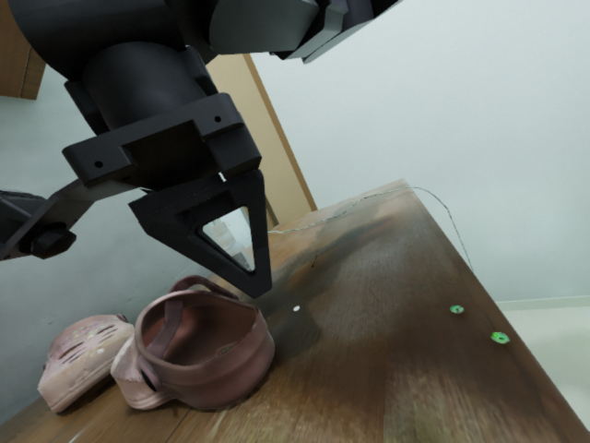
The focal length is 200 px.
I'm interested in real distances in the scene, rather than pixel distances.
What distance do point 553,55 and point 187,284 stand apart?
1.286 m

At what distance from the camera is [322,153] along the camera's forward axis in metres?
1.106

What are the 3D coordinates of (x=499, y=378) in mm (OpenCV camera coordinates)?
(79, 61, 76)

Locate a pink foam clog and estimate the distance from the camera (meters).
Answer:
(192, 341), 0.183 meters

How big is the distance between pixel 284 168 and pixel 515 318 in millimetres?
1382

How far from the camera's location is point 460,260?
147 millimetres

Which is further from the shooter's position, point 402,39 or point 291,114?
point 291,114

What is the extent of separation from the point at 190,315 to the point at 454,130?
113.9 centimetres

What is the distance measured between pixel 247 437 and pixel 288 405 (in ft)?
0.075

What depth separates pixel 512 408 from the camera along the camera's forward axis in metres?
0.068

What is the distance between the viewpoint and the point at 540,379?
7.1 centimetres

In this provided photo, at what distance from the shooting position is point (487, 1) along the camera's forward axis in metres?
0.703

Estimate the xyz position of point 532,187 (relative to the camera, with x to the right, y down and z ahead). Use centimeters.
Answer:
(98.1, -13.9, 81.2)

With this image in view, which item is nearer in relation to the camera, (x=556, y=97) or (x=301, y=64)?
(x=556, y=97)

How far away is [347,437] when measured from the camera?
0.080 m

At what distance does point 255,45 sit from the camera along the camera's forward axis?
0.163m

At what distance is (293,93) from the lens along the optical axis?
3.489 ft

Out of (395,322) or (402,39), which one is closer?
(395,322)
